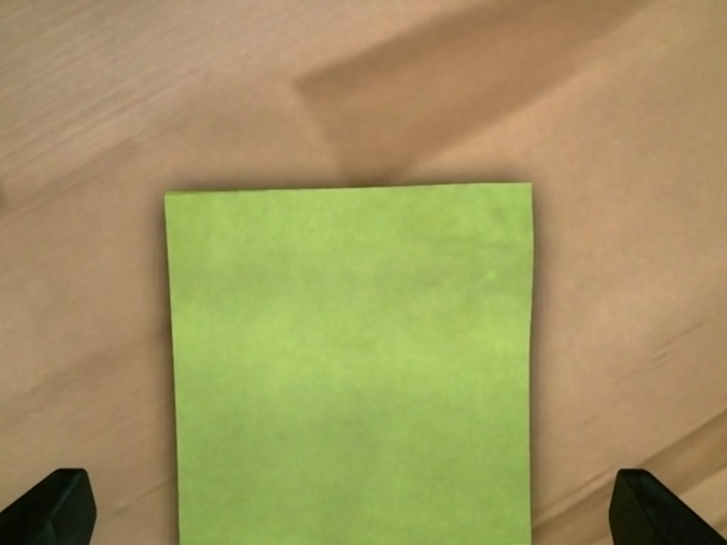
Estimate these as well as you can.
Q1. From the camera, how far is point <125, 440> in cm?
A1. 17

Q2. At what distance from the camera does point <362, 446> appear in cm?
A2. 16

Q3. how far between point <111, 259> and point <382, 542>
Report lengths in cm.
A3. 9

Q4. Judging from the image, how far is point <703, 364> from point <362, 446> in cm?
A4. 8

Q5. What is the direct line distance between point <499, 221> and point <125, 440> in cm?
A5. 10

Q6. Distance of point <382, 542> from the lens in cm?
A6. 16

